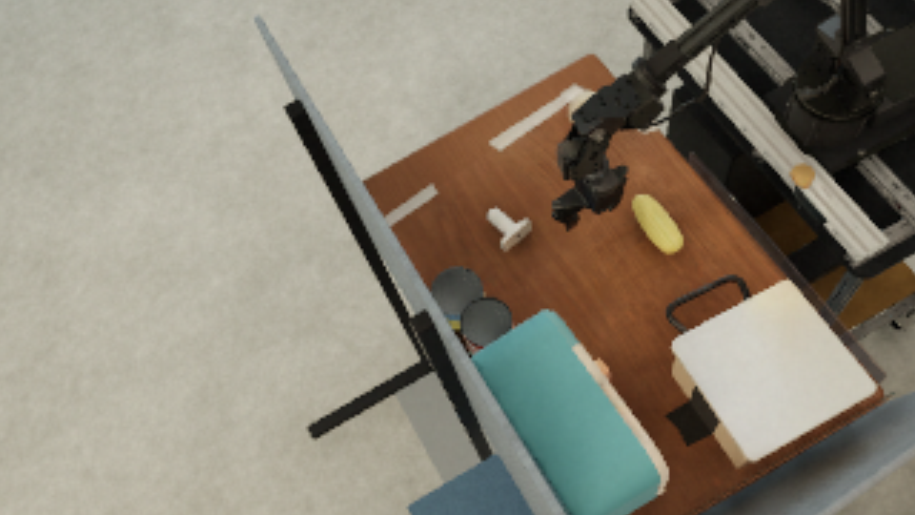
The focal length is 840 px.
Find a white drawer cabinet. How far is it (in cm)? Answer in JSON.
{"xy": [764, 401], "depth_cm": 86.0}
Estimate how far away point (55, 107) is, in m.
2.222
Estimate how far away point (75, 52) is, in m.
2.286
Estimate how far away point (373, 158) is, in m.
1.981
